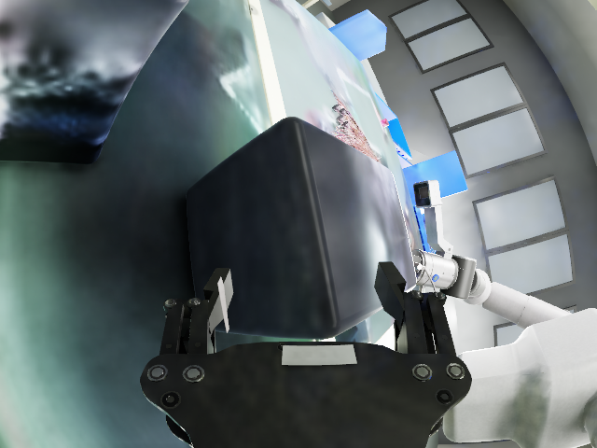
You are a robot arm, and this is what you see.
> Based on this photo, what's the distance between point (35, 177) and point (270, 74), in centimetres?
They're about 42.7 cm apart.
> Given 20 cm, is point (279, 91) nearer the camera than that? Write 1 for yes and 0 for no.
0
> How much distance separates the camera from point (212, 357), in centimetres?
The depth is 6.3 cm.
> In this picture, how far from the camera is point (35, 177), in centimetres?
Around 13.9 cm.
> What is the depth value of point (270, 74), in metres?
Around 0.445 m.
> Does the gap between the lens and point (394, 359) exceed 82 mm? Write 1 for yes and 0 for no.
0
